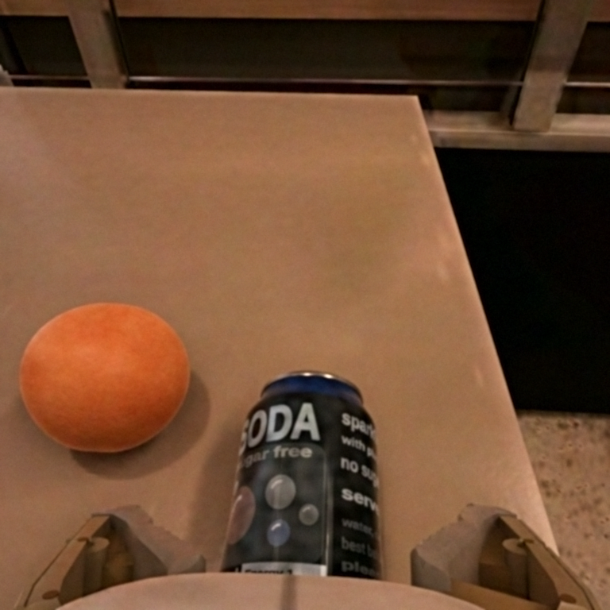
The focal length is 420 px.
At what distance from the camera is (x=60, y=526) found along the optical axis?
213mm

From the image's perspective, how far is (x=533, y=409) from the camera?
1171 millimetres

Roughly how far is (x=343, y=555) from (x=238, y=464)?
0.061m

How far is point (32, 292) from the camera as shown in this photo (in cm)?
32.4

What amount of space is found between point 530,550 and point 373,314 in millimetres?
215

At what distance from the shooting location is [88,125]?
0.519m

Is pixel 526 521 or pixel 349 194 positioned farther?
pixel 349 194

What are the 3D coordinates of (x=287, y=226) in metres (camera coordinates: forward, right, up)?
(0.381, -0.015, 0.070)

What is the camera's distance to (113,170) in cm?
44.7

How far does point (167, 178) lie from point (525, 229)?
608 mm

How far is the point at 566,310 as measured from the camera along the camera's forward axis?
0.879 m

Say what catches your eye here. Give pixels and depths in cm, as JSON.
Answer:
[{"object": "orange fruit", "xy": [127, 359], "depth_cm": 19.6}]

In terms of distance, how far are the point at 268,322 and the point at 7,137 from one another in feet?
1.412

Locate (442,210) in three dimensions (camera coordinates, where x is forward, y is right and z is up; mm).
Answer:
(399, 130, 89)

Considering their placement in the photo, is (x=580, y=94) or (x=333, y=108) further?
(x=580, y=94)

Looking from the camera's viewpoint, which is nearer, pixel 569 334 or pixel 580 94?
pixel 580 94

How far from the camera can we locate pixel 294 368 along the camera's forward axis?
27.7 centimetres

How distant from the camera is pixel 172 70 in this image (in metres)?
0.699
